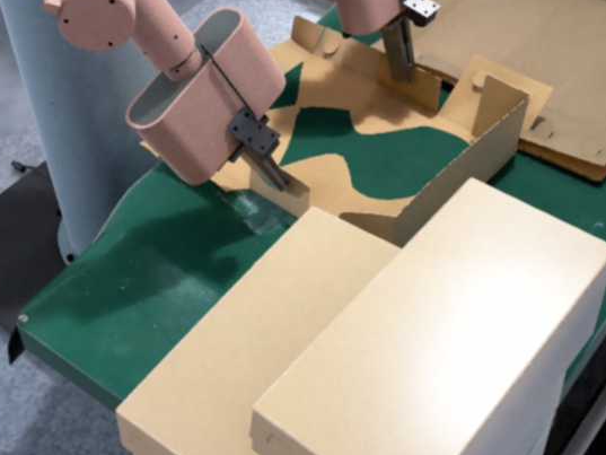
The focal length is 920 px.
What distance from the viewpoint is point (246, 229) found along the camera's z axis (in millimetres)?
1003

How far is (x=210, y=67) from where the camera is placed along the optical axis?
83.4 cm

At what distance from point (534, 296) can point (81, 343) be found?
0.485m

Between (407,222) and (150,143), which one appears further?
(407,222)

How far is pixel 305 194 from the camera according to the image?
0.975 metres

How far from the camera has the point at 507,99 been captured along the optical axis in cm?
102.8

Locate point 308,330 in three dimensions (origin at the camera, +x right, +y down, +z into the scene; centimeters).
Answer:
(0.4, 7.6, 68.7)

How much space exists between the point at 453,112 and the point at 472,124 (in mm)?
29

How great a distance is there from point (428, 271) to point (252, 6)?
50.20 inches

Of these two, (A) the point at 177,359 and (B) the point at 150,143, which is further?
(B) the point at 150,143

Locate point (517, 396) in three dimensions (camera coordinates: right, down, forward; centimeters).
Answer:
(12.8, 10.1, 56.9)

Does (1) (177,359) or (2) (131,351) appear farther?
(2) (131,351)

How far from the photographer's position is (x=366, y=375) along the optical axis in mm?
553

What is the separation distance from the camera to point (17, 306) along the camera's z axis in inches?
49.22

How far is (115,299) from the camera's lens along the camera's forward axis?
940 millimetres

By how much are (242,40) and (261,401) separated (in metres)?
0.414

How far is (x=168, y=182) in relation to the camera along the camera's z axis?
1055 millimetres
